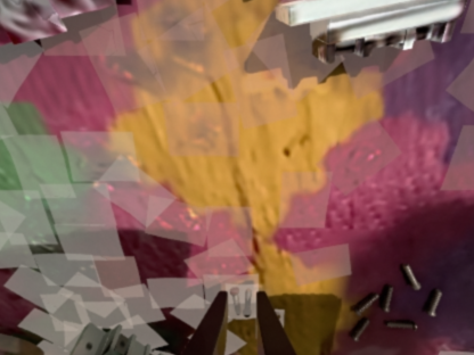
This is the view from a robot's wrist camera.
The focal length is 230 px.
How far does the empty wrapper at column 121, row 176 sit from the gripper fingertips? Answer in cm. 7.7
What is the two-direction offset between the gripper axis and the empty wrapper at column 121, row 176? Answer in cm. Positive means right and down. -4.8, -6.0
